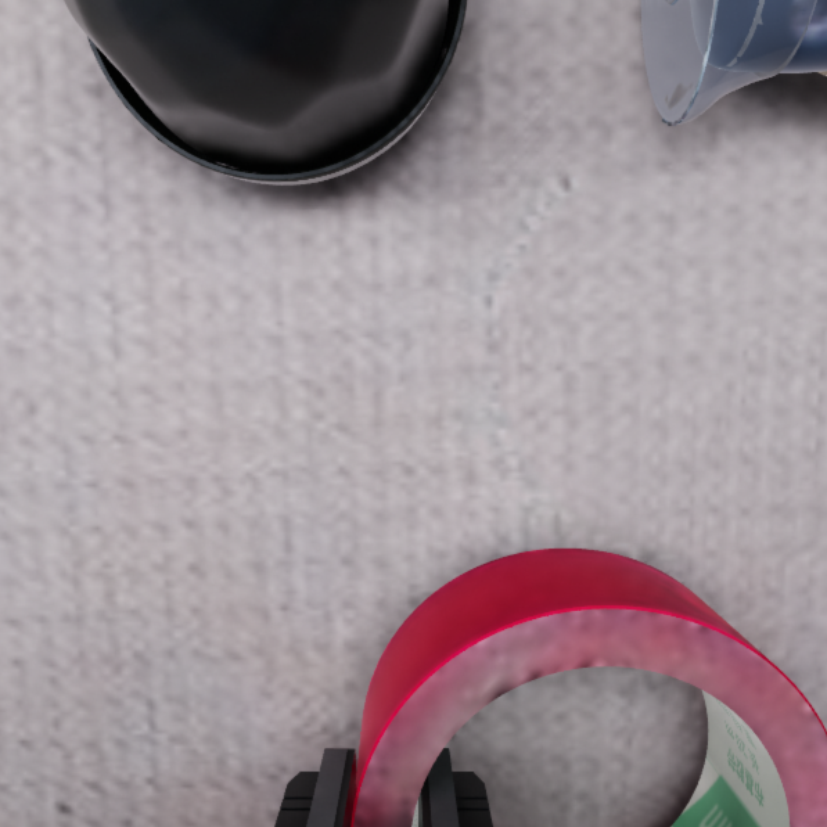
Along the gripper's pointing direction, the black container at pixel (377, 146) lies ahead of the fingertips by 2 centimeters.
In its own frame, the gripper should go toward the black container by 0 centimeters left and 14 centimeters up.
